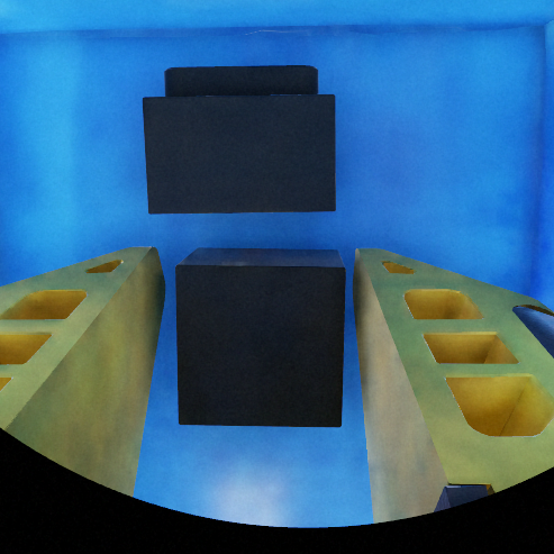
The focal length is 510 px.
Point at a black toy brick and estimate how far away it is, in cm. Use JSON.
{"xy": [229, 132], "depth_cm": 8.4}
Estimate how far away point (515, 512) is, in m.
0.015
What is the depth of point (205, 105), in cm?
8.4
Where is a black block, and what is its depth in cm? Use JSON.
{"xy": [264, 341], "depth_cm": 9.7}
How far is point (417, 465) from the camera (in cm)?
5.8
